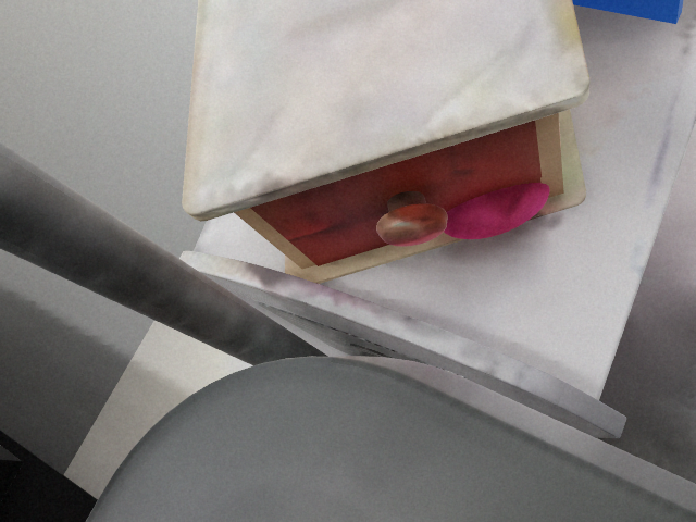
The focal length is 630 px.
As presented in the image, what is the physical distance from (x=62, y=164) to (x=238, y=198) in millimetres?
1510

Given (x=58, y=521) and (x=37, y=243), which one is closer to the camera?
(x=37, y=243)

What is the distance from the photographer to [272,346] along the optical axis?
302 mm

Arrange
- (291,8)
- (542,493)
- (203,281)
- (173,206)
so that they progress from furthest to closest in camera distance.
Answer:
(173,206) > (291,8) > (203,281) > (542,493)

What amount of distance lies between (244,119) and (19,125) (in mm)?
1682

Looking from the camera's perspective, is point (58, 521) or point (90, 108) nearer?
point (58, 521)

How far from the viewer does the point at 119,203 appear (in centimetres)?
148.6

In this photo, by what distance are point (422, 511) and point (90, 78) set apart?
1.785 meters

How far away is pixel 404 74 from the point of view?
0.850 ft

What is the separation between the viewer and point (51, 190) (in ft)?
0.562

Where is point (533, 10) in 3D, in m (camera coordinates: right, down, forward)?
(0.074, -0.100, 0.251)

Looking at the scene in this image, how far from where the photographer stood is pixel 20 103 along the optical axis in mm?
1729

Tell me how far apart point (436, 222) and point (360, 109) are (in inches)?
2.50

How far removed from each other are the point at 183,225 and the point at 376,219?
3.794 ft

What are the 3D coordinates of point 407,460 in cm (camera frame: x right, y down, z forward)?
(1.2, 3.9, 12.3)

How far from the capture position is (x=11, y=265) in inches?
60.09

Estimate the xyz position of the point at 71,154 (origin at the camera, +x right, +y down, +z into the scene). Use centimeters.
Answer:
(-70.3, -26.9, 159.5)

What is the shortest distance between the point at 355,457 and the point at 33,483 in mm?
1277

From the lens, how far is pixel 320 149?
258 mm

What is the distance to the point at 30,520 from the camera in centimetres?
116.3

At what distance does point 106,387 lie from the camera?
4.326 feet

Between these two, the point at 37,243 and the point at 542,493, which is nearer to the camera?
the point at 542,493

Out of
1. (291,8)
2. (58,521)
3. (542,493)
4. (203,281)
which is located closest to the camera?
(542,493)
